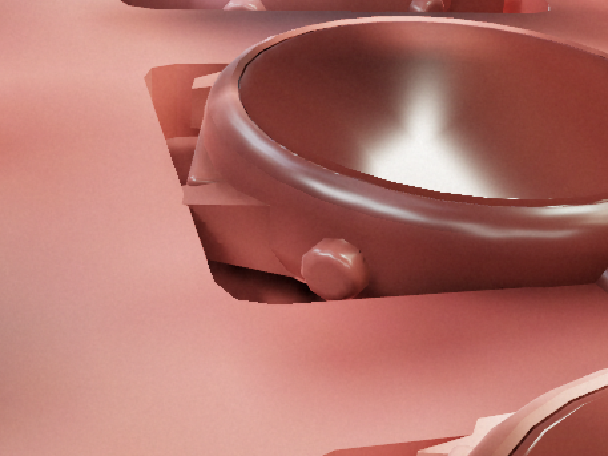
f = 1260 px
Please estimate how far the spot at pixel [233, 383] lies from the watch case at [426, 132]. [centimetres] Use a full sentence.
The straight-line distance between the spot at pixel [233, 383] and the watch case at [426, 132] is 3.6 centimeters.
Please estimate how far the spot at pixel [515, 235] lies from the spot at pixel [101, 326]. [centimetres] Use a full sentence.
The straight-line distance between the spot at pixel [515, 235] and the spot at pixel [101, 326] is 3.3 centimeters.
Please estimate how far the spot at pixel [447, 415] lies from the spot at pixel [514, 293]. [centimetres] Use a full sentence.
The straight-line distance between the spot at pixel [447, 415] and the spot at pixel [514, 293] is 1.8 centimeters.
